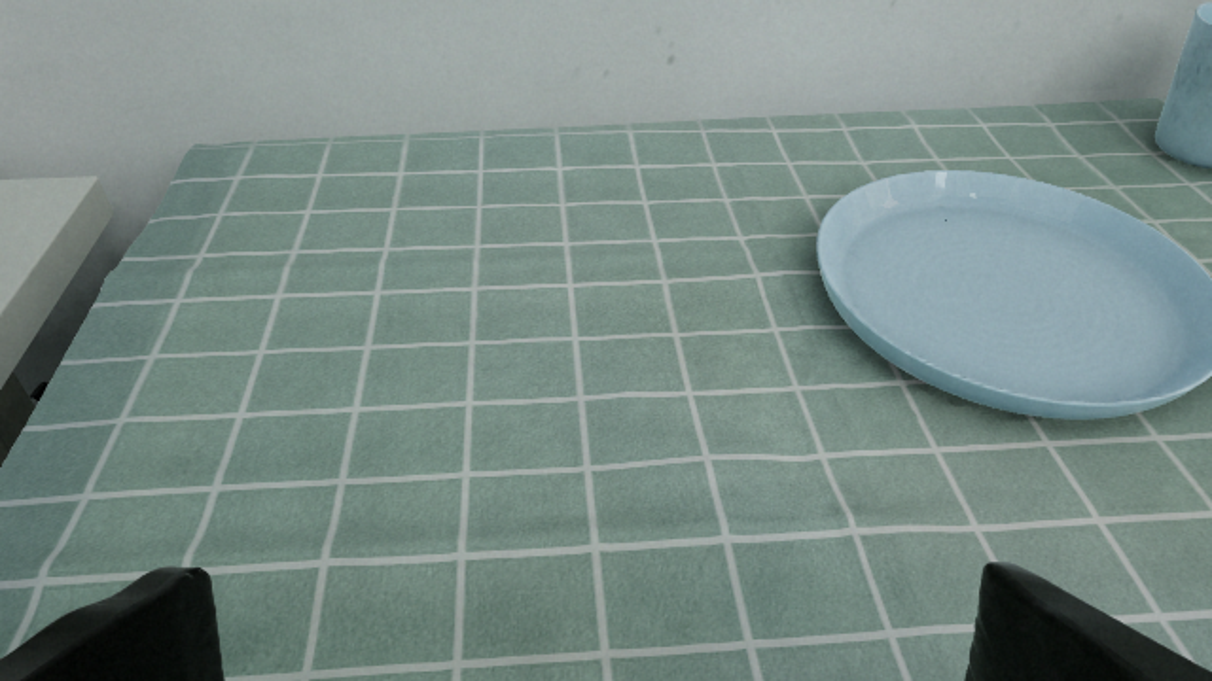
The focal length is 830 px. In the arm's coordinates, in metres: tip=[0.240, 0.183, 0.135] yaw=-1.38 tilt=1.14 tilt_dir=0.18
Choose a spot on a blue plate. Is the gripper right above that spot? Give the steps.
Blue plate: at (983, 311)
Going straight down, the gripper lands: below the picture
Offset right in the picture ≈ 0.183 m
Offset up in the picture ≈ 0.247 m
Picture right, in the arm's axes = (cos(yaw), sin(yaw)) = (cos(-1.38), sin(-1.38)) = (0.190, -0.982)
Picture up, in the arm's axes = (-sin(yaw), cos(yaw)) = (0.982, 0.190)
Move = offset right × picture right + offset up × picture up = 0.183 × (0.190, -0.982) + 0.247 × (0.982, 0.190) = (0.277, -0.133) m
Goal = tip + move = (0.240, 0.183) + (0.277, -0.133) = (0.517, 0.050) m
Length of the move = √(0.277² + (-0.133)²) = 0.307 m
Lined up (within 0.02 m)? 0.307 ≥ 0.02, so no
